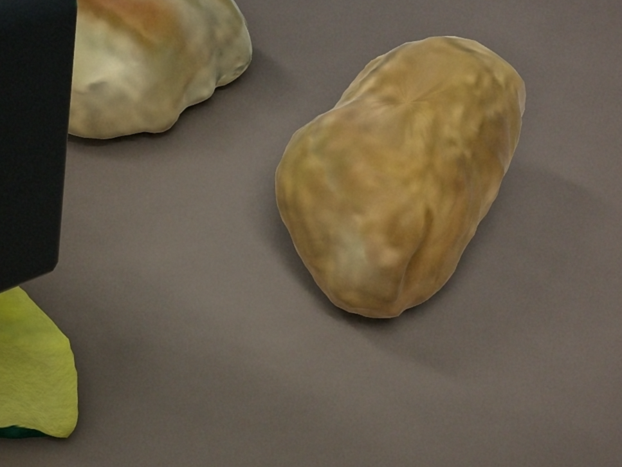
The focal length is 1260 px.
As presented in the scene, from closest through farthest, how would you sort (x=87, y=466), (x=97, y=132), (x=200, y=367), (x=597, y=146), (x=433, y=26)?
1. (x=87, y=466)
2. (x=200, y=367)
3. (x=97, y=132)
4. (x=597, y=146)
5. (x=433, y=26)

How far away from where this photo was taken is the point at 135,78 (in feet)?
1.115

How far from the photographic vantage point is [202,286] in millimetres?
309

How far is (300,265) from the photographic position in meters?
0.318

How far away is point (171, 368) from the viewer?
28.8cm

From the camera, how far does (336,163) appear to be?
286mm

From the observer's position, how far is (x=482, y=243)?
0.329 m

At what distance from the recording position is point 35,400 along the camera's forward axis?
0.852 ft

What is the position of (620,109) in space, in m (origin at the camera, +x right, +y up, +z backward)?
(0.093, 0.037, -0.378)

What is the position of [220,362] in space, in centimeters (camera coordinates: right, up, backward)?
(-2.1, -3.0, -29.1)

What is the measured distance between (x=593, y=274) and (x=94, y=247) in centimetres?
12.7

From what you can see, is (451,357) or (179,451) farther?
(451,357)

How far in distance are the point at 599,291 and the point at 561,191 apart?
1.53 inches

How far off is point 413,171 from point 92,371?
8.6cm

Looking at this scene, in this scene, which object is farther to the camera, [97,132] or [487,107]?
[97,132]

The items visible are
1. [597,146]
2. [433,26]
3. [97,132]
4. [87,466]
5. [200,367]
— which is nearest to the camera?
[87,466]

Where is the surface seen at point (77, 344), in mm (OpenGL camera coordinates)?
(-54, -26, -292)

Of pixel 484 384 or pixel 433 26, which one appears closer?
pixel 484 384

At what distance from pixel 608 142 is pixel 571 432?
0.112 meters

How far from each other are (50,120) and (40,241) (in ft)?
0.079

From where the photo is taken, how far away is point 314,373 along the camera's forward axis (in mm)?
291

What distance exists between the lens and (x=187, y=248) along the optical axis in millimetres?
319

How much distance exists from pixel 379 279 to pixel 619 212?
91 mm
